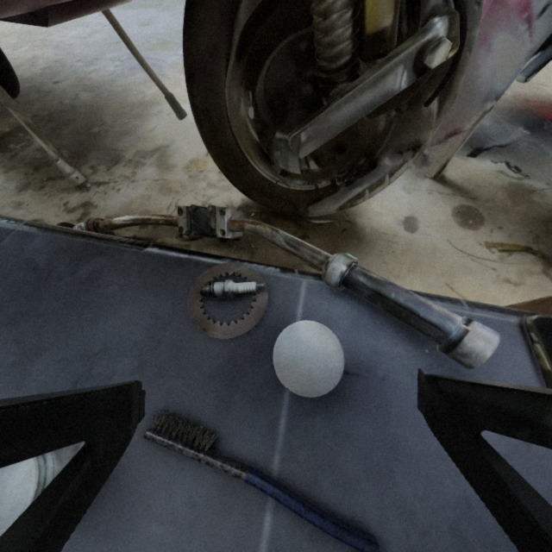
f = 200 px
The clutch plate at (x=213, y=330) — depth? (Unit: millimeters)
230 millimeters

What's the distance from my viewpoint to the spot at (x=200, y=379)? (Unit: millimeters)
211 millimeters

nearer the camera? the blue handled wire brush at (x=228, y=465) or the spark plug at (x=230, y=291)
The blue handled wire brush

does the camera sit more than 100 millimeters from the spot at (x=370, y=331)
Yep

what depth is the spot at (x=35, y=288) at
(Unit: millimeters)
256 millimeters

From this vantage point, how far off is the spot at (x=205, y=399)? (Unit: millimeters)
203 millimeters

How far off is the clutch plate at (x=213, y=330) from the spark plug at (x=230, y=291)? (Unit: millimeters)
47 millimeters

